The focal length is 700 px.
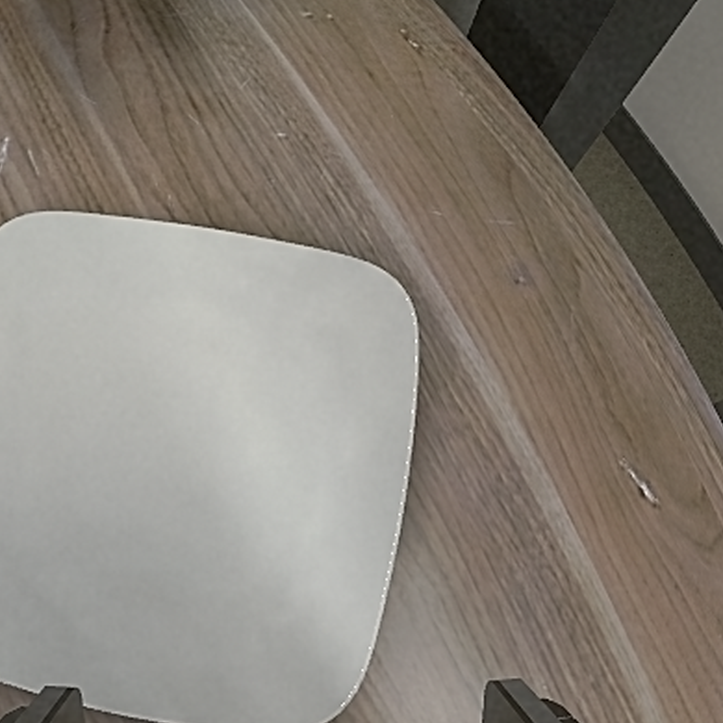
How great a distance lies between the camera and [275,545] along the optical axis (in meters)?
0.280

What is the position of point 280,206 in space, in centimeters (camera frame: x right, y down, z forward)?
(-3.8, -7.6, 33.8)

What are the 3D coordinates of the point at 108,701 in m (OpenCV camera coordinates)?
(-0.098, 0.131, 0.239)

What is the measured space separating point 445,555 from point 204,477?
109 mm

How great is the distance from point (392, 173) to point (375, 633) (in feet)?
0.731

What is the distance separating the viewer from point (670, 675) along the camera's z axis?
0.967 feet

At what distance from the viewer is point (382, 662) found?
27.8 cm

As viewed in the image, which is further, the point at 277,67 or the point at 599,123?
the point at 599,123

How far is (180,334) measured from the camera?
304mm

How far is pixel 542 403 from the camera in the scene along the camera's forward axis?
32.6 centimetres

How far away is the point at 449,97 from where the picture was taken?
0.377 metres

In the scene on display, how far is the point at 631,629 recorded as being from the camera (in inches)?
11.77

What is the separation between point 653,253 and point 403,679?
1362mm

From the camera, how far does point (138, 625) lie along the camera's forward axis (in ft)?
0.854

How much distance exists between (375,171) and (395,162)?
13 millimetres

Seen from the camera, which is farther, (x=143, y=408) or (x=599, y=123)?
(x=599, y=123)

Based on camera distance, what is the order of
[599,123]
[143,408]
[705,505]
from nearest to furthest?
[143,408], [705,505], [599,123]
